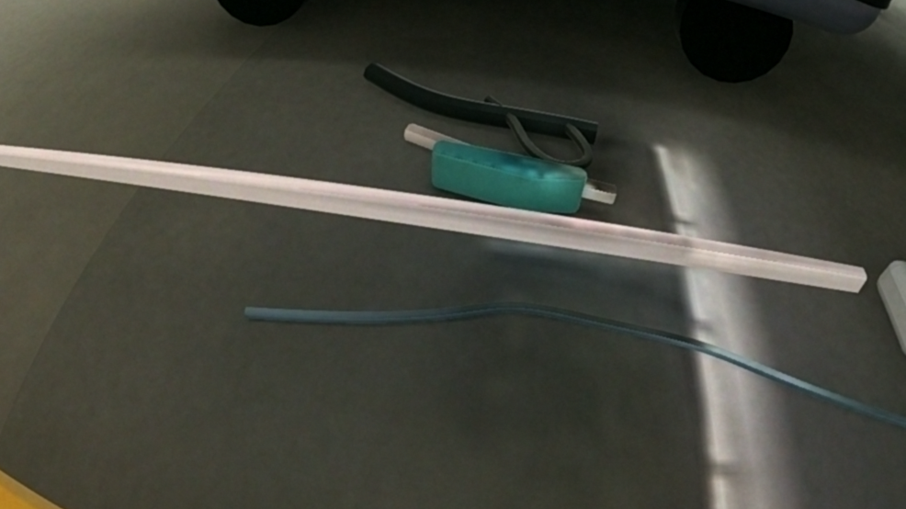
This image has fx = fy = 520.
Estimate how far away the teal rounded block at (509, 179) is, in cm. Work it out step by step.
Real size ~ 11.2 cm
Opposite edges: (431, 163), (613, 202)
Size in the image = sqrt((613 - 431)**2 + (202 - 163)**2) = 186 px
Depth = focal length * real size / size in the image = 520 * 11.2 / 186 = 31.3 cm
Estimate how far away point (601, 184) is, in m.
0.31
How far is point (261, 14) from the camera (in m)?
0.44
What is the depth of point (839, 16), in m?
0.36
